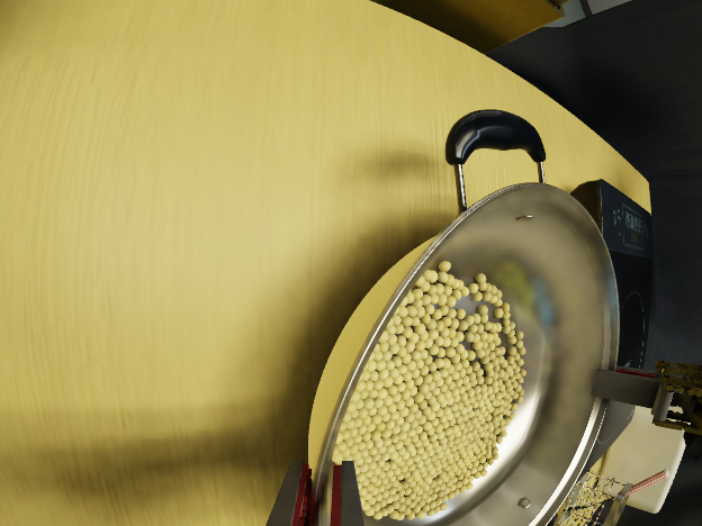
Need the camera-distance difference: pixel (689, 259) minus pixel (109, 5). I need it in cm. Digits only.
56
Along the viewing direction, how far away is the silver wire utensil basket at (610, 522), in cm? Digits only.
29
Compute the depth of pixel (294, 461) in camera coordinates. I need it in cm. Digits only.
11
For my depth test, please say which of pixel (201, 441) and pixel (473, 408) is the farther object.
pixel (473, 408)
